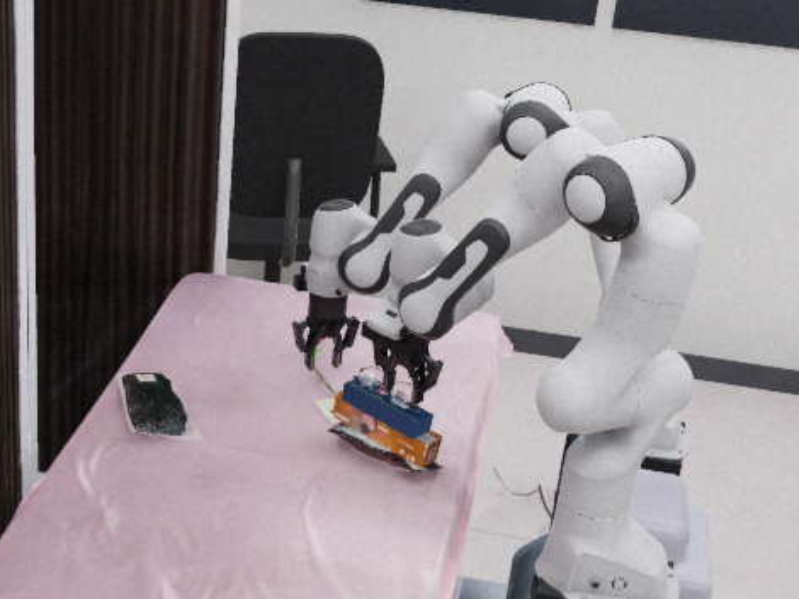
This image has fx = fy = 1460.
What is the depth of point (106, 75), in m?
3.223
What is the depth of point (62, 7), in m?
3.151
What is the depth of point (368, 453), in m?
2.630
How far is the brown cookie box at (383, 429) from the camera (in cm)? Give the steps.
Physical span ≈ 21.5 cm
Edge pixels: (333, 407), (437, 454)
Span in pixels = √((437 − 333)² + (454 − 407)²) = 114 px
Distance from the camera = focal length × physical span / span in pixels = 1460 × 21.5 / 114 = 275.4 cm
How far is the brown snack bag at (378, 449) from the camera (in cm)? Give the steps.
Physical span ≈ 20.2 cm
Edge pixels: (330, 429), (429, 471)
Span in pixels = √((429 − 330)² + (471 − 429)²) = 108 px
Distance from the camera = focal length × physical span / span in pixels = 1460 × 20.2 / 108 = 273.1 cm
